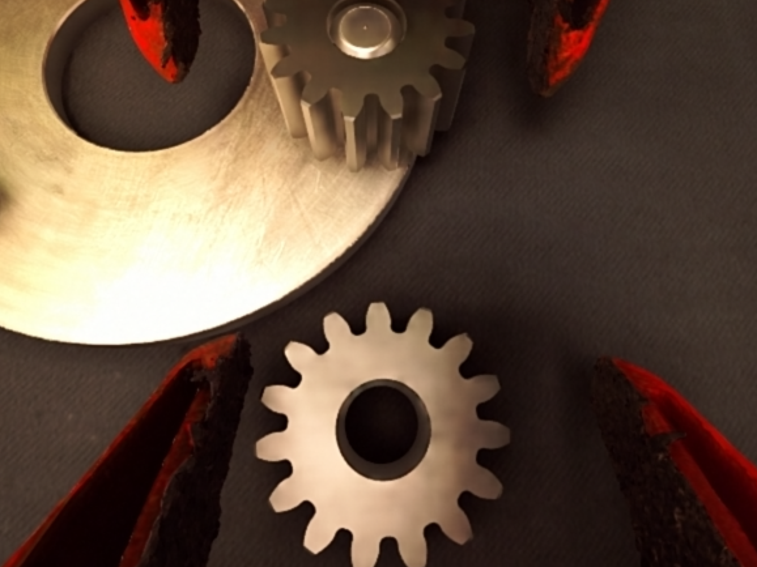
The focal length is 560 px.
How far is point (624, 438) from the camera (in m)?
0.086
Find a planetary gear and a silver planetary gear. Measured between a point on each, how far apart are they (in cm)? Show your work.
Planetary gear: pixel (327, 456), depth ~ 9.0 cm
Silver planetary gear: pixel (349, 114), depth ~ 10.3 cm
Gap across the image ~ 5.8 cm
Depth gap = 10.3 - 9.0 = 1.3 cm
Distance = sqrt(gap across the image**2 + depth gap**2) = sqrt(5.8**2 + 1.3**2) = 5.9 cm
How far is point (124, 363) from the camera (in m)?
0.120
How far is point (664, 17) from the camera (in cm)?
15.2
